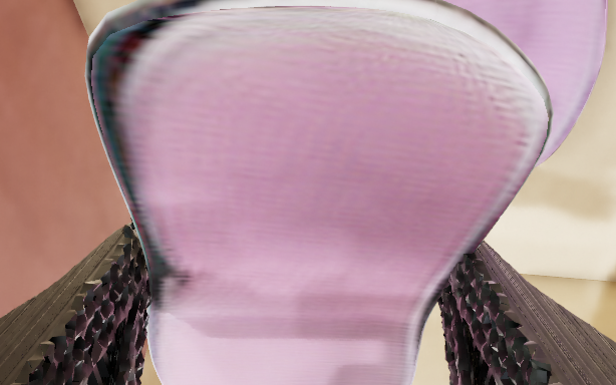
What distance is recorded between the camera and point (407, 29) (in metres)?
0.070

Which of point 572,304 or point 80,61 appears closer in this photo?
point 80,61

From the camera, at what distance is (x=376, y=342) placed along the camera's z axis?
17.4 cm

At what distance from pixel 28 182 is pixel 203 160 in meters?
0.153

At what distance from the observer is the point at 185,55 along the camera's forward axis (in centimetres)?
7.5

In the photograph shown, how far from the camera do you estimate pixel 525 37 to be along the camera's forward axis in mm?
229

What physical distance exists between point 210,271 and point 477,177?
6.0 centimetres

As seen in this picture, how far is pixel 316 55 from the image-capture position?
0.074 m

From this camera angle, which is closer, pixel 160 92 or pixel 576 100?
pixel 160 92

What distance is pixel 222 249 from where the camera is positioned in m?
0.123

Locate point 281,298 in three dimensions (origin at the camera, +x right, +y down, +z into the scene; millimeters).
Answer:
(-6, 24, 147)

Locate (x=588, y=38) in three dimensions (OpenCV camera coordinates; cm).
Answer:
(9.7, -5.3, 22.4)

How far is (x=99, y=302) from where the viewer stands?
0.363 ft

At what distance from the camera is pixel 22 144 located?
0.719 ft

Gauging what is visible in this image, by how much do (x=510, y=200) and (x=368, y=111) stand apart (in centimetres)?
3.3

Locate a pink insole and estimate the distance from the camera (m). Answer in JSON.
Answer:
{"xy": [261, 255], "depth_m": 0.126}

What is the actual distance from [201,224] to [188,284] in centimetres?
3.0

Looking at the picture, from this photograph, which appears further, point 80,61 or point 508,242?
point 508,242
